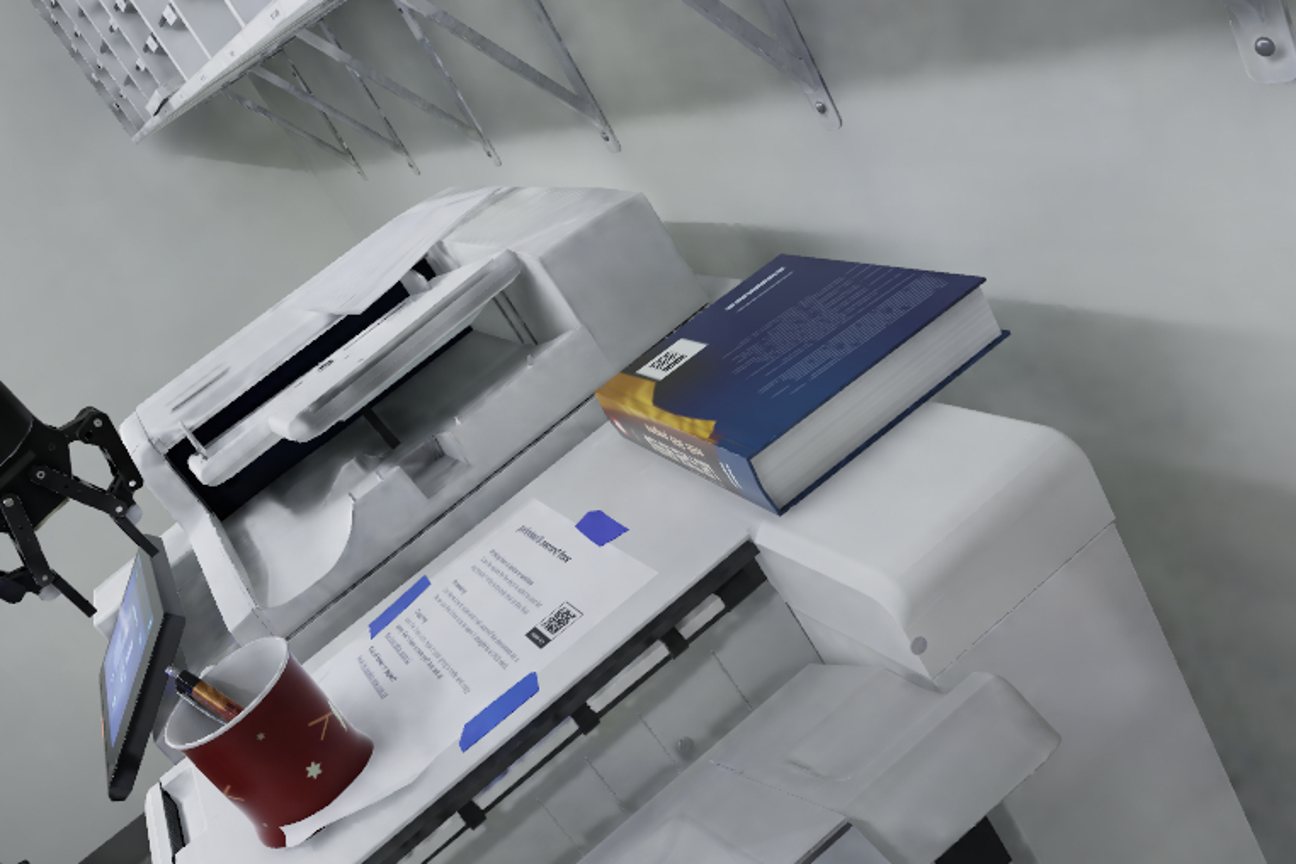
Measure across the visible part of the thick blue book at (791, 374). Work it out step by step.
Actual size ≈ 20.3 cm
Opposite edges: (675, 462), (931, 270)
Size in the image = sqrt((931 - 675)^2 + (462 - 270)^2) = 320 px
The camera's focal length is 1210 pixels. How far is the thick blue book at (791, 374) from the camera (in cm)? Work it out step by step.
Depth = focal length * actual size / size in the image = 1210 * 20.3 / 320 = 76.8 cm
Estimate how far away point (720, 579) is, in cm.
72.1
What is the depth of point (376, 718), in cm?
80.0
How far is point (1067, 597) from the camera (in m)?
0.654
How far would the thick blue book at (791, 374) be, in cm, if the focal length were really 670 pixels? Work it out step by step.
Depth = focal length * actual size / size in the image = 670 * 20.3 / 320 = 42.5 cm
